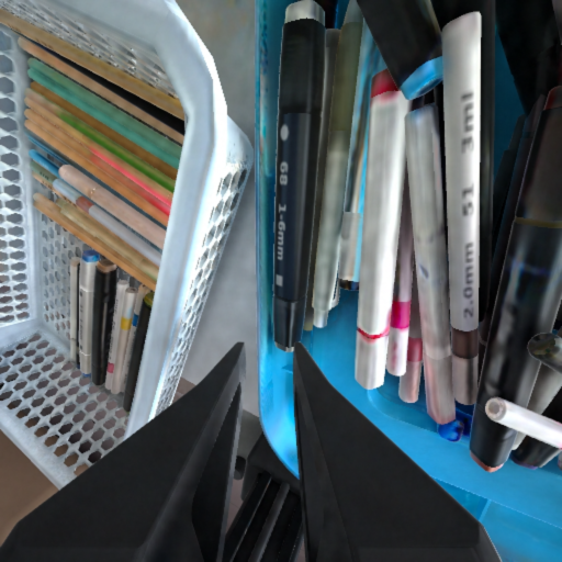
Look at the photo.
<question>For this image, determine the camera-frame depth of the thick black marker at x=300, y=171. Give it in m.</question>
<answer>0.118 m.</answer>
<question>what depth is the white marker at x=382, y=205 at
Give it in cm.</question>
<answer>It's about 10.5 cm away.</answer>
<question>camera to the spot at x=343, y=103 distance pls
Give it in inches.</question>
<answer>4.3 in or so.</answer>
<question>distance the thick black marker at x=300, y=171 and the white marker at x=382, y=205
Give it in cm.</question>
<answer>It's about 3.8 cm.</answer>
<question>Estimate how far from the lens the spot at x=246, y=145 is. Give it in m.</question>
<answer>Roughly 0.138 m from the viewpoint.</answer>
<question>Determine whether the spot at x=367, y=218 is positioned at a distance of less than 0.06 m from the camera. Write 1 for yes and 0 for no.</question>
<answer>0</answer>
